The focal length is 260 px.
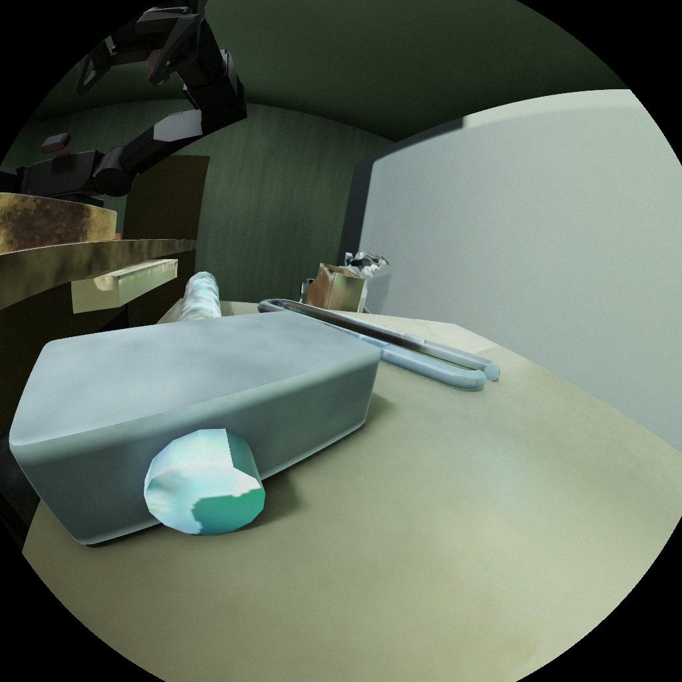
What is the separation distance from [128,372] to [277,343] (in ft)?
0.14

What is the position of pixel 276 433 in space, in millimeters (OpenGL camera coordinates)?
(-15, -22, -59)

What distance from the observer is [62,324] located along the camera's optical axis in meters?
0.15

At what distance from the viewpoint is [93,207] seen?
0.16 metres

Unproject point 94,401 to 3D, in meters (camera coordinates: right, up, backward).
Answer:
(-0.044, -0.011, -0.032)

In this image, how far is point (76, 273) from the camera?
0.09 metres

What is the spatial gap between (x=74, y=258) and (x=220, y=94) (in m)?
0.45

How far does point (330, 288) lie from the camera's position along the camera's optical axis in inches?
10.39

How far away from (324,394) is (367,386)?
0.02 metres

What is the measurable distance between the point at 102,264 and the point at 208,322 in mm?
126

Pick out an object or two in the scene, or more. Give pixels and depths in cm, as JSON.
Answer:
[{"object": "metal handle", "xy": [461, 377], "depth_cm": 13.1}, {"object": "crumpled wrapping", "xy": [369, 263], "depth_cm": 41.1}]

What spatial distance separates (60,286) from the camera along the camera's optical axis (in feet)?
0.47

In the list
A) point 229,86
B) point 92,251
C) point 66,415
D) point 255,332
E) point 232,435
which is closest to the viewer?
point 66,415

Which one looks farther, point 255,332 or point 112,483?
point 255,332

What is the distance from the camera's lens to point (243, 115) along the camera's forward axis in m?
0.38

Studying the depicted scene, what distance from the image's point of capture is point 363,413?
0.09 meters

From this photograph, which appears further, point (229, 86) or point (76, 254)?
point (229, 86)

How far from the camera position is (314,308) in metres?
0.22
